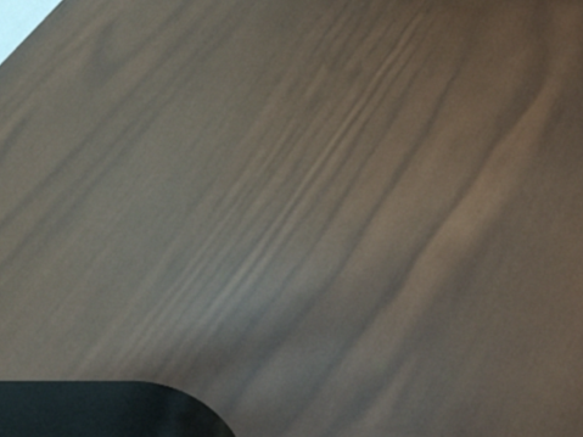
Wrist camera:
what depth is the spot at pixel (x=250, y=201) at
=> Around 362mm.
Looking at this photo, what's the depth of the spot at pixel (x=565, y=90)?
=> Around 328mm.
Which one is more distant from the lens: the spot at pixel (x=555, y=405) or the spot at pixel (x=225, y=263)?
=> The spot at pixel (x=225, y=263).
Quick check: how far is the spot at pixel (x=565, y=90) from the spot at pixel (x=555, y=405)?
=> Around 131mm.
Please tell me the depth of the spot at pixel (x=424, y=379) as seen from the camera.
=> Around 275mm.
How far away from the viewer does the spot at pixel (x=100, y=342) sit?
=> Around 346mm.
Compute the depth of the spot at pixel (x=539, y=100) in camera coordinates.
=> Around 330mm.
Let me check the distance from the spot at pixel (x=225, y=263) to the spot at pixel (x=100, y=342).
=> Around 59mm.
